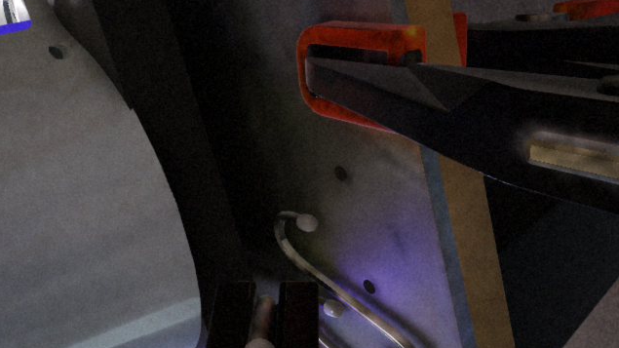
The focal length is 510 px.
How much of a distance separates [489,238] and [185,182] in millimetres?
101

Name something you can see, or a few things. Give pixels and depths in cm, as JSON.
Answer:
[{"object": "metal hook", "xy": [302, 220], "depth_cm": 17.8}]

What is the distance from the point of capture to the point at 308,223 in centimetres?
17.6

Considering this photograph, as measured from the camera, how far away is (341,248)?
176mm

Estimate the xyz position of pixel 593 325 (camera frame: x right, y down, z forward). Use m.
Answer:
(0.606, 0.322, 1.101)

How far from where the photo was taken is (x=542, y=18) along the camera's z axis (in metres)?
0.174

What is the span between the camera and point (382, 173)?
0.148m

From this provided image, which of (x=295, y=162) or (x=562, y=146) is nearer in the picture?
(x=562, y=146)

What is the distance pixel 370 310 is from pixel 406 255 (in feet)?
0.096

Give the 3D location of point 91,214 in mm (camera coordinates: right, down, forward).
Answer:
(-65, 12, 152)

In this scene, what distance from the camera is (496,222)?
1.075 feet

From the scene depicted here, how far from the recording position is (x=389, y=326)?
166mm

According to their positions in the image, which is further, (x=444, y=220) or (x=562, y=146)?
(x=444, y=220)

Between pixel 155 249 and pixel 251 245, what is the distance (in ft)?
0.222

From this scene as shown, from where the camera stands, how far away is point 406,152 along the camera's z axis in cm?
13.9

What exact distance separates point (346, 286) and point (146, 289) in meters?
0.068

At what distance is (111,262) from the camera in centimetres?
15.6

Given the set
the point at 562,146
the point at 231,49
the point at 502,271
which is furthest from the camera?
the point at 502,271
